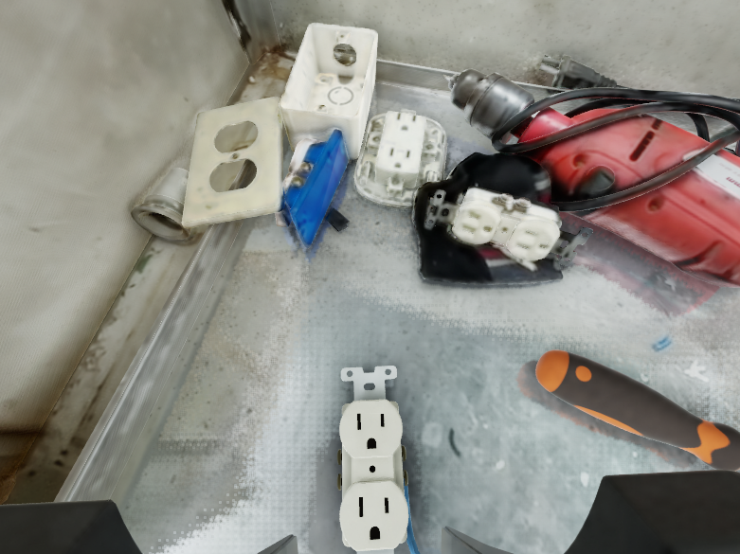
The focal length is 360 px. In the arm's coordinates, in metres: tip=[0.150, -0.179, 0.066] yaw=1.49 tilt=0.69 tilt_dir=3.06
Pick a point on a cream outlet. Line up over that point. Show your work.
Cream outlet: pixel (505, 230)
Where the gripper would land: (369, 517)
Error right in the image ≈ 0.097 m
Error up in the image ≈ 0.161 m
Image right, in the arm's axes = (cos(yaw), sin(yaw)) = (cos(1.49), sin(1.49)) = (0.081, 0.997)
Image up, in the arm's axes = (-sin(yaw), cos(yaw)) = (-0.997, 0.081)
Move = error right · image right + error up · image up = 0.097 · (0.081, 0.997) + 0.161 · (-0.997, 0.081) = (-0.153, 0.110) m
Goal = tip + move = (0.150, -0.179) + (-0.153, 0.110) = (-0.003, -0.069) m
Distance to move = √((-0.153)² + 0.110²) = 0.188 m
Lined up to begin with (within 0.02 m)? 0.188 ≥ 0.02, so no
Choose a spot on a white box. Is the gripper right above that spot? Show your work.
White box: pixel (323, 103)
Where the gripper would land: (369, 517)
Error right in the image ≈ -0.034 m
Error up in the image ≈ 0.313 m
Image right, in the arm's axes = (cos(yaw), sin(yaw)) = (cos(1.49), sin(1.49)) = (0.081, 0.997)
Image up, in the arm's axes = (-sin(yaw), cos(yaw)) = (-0.997, 0.081)
Move = error right · image right + error up · image up = -0.034 · (0.081, 0.997) + 0.313 · (-0.997, 0.081) = (-0.315, -0.009) m
Goal = tip + move = (0.150, -0.179) + (-0.315, -0.009) = (-0.165, -0.188) m
Distance to move = √((-0.315)² + (-0.009)²) = 0.315 m
Lined up (within 0.02 m)? 0.315 ≥ 0.02, so no
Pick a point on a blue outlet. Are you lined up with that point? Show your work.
Blue outlet: pixel (314, 164)
Where the gripper would land: (369, 517)
Error right in the image ≈ -0.034 m
Error up in the image ≈ 0.214 m
Image right, in the arm's axes = (cos(yaw), sin(yaw)) = (cos(1.49), sin(1.49)) = (0.081, 0.997)
Image up, in the arm's axes = (-sin(yaw), cos(yaw)) = (-0.997, 0.081)
Move = error right · image right + error up · image up = -0.034 · (0.081, 0.997) + 0.214 · (-0.997, 0.081) = (-0.216, -0.017) m
Goal = tip + move = (0.150, -0.179) + (-0.216, -0.017) = (-0.066, -0.196) m
Distance to move = √((-0.216)² + (-0.017)²) = 0.217 m
Lined up (within 0.02 m)? 0.217 ≥ 0.02, so no
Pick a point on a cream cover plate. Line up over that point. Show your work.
Cream cover plate: pixel (239, 204)
Where the gripper would land: (369, 517)
Error right in the image ≈ -0.085 m
Error up in the image ≈ 0.184 m
Image right, in the arm's axes = (cos(yaw), sin(yaw)) = (cos(1.49), sin(1.49)) = (0.081, 0.997)
Image up, in the arm's axes = (-sin(yaw), cos(yaw)) = (-0.997, 0.081)
Move = error right · image right + error up · image up = -0.085 · (0.081, 0.997) + 0.184 · (-0.997, 0.081) = (-0.190, -0.070) m
Goal = tip + move = (0.150, -0.179) + (-0.190, -0.070) = (-0.040, -0.249) m
Distance to move = √((-0.190)² + (-0.070)²) = 0.202 m
Lined up to begin with (within 0.02 m)? 0.202 ≥ 0.02, so no
